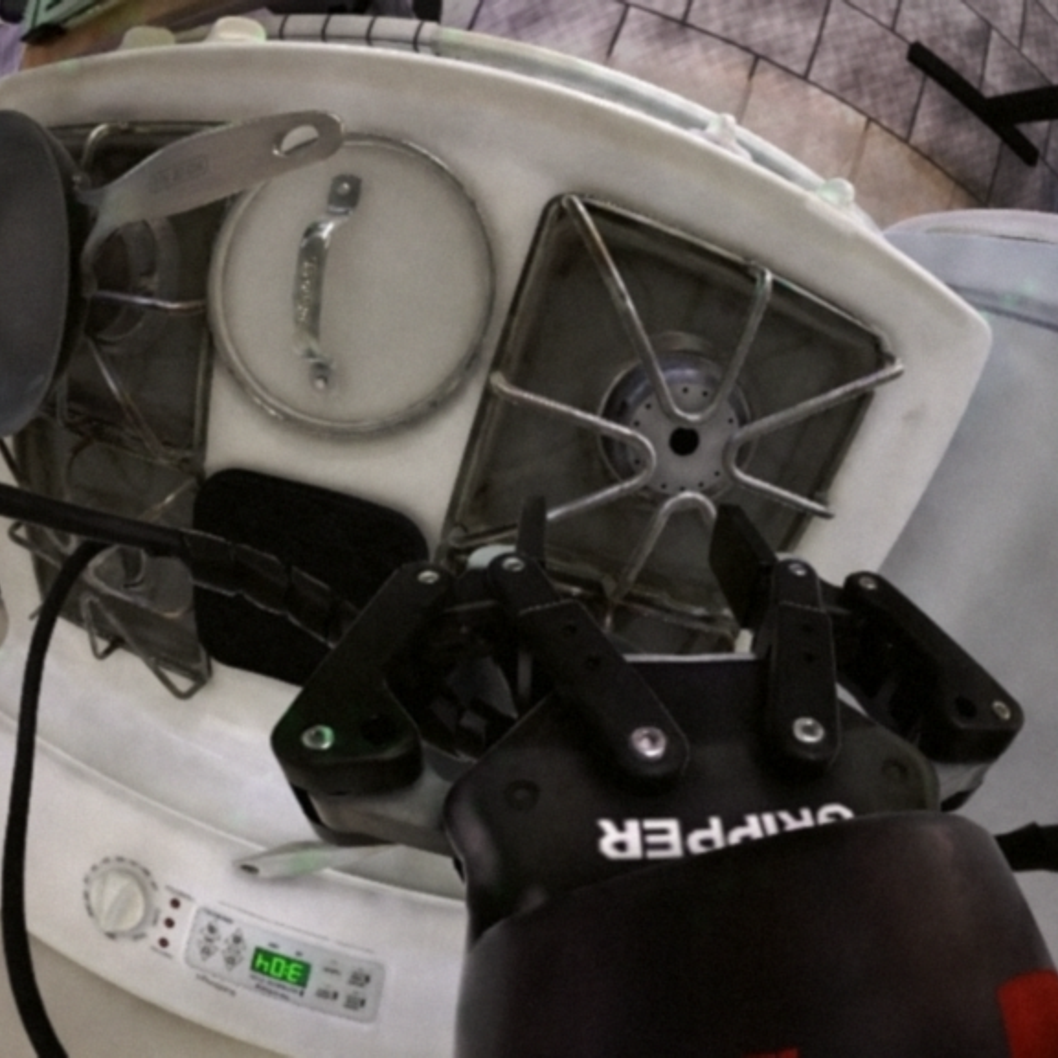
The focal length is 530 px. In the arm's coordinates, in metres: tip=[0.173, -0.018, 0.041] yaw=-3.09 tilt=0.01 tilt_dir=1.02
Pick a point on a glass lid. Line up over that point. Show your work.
Glass lid: at (302, 303)
Spot straight below the gripper: (599, 427)
Error right in the image ~ -0.139 m
Error up in the image ~ 0.065 m
Image right, in the arm's axes = (cos(yaw), sin(yaw)) = (cos(-3.09), sin(-3.09)) = (-0.999, -0.052)
Image up, in the arm's axes = (-sin(yaw), cos(yaw)) = (0.052, -0.999)
Move = error right * image right + error up * image up = -0.139 * (-0.999, -0.052) + 0.065 * (0.052, -0.999) = (0.142, -0.058) m
New position = tip + move = (0.173, -0.018) + (0.142, -0.058) = (0.315, -0.076) m
Length of the move = sqrt(0.142**2 + (-0.058)**2) = 0.153 m
Lined up before moving (within 0.02 m)? 0.153 >= 0.02, so no
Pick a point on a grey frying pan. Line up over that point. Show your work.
Grey frying pan: at (10, 241)
Spot straight below the gripper: (599, 427)
Error right in the image ~ -0.378 m
Error up in the image ~ 0.149 m
Image right, in the arm's axes = (cos(yaw), sin(yaw)) = (cos(-3.09), sin(-3.09)) = (-0.999, -0.052)
Image up, in the arm's axes = (-sin(yaw), cos(yaw)) = (0.052, -0.999)
Move = error right * image right + error up * image up = -0.378 * (-0.999, -0.052) + 0.149 * (0.052, -0.999) = (0.385, -0.129) m
New position = tip + move = (0.173, -0.018) + (0.385, -0.129) = (0.558, -0.147) m
Length of the move = sqrt(0.385**2 + (-0.129)**2) = 0.406 m
Lined up before moving (within 0.02 m)? 0.406 >= 0.02, so no
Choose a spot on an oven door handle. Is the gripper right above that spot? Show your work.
Oven door handle: at (564, 67)
Spot straight below the gripper: (599, 427)
Error right in the image ~ -0.016 m
Error up in the image ~ 0.240 m
Image right, in the arm's axes = (cos(yaw), sin(yaw)) = (cos(-3.09), sin(-3.09)) = (-0.999, -0.052)
Image up, in the arm's axes = (-sin(yaw), cos(yaw)) = (0.052, -0.999)
Move = error right * image right + error up * image up = -0.016 * (-0.999, -0.052) + 0.240 * (0.052, -0.999) = (0.028, -0.239) m
New position = tip + move = (0.173, -0.018) + (0.028, -0.239) = (0.201, -0.257) m
Length of the move = sqrt(0.028**2 + (-0.239)**2) = 0.241 m
Lined up (within 0.02 m)? 0.241 >= 0.02, so no
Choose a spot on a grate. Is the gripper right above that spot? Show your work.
Grate: at (116, 625)
Spot straight below the gripper: (599, 427)
Error right in the image ~ -0.367 m
Error up in the image ~ -0.156 m
Image right, in the arm's axes = (cos(yaw), sin(yaw)) = (cos(-3.09), sin(-3.09)) = (-0.999, -0.052)
Image up, in the arm's axes = (-sin(yaw), cos(yaw)) = (0.052, -0.999)
Move = error right * image right + error up * image up = -0.367 * (-0.999, -0.052) + (-0.156) * (0.052, -0.999) = (0.359, 0.175) m
New position = tip + move = (0.173, -0.018) + (0.359, 0.175) = (0.532, 0.157) m
Length of the move = sqrt(0.359**2 + 0.175**2) = 0.399 m
Lined up (within 0.02 m)? 0.399 >= 0.02, so no
